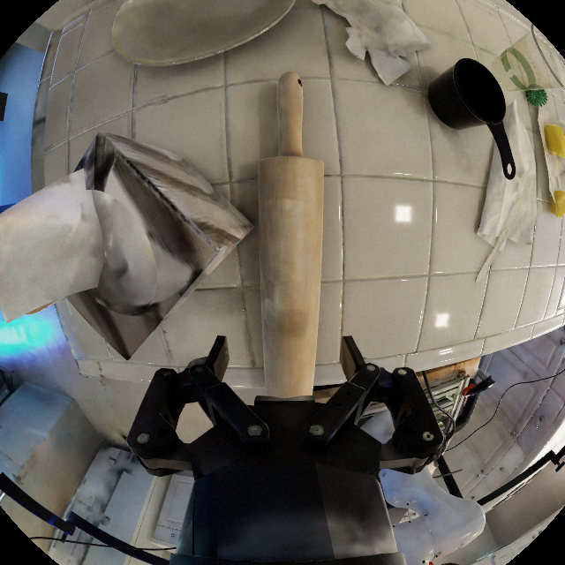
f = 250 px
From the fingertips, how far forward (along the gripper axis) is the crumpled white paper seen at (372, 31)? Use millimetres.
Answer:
76 millimetres
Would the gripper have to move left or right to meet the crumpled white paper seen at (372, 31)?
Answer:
Right
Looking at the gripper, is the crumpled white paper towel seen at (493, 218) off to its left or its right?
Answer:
Right
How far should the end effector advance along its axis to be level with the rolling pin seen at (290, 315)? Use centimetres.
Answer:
3.0 centimetres
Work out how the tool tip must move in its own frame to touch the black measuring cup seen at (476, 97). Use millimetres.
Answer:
228 millimetres to the right; 255 millimetres up; 68 millimetres forward
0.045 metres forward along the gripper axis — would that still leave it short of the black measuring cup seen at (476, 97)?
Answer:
Yes
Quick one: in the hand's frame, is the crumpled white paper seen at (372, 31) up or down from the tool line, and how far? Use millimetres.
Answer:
313 millimetres up
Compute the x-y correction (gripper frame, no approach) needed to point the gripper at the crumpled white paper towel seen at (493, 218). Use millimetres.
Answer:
263 millimetres to the right; 105 millimetres up
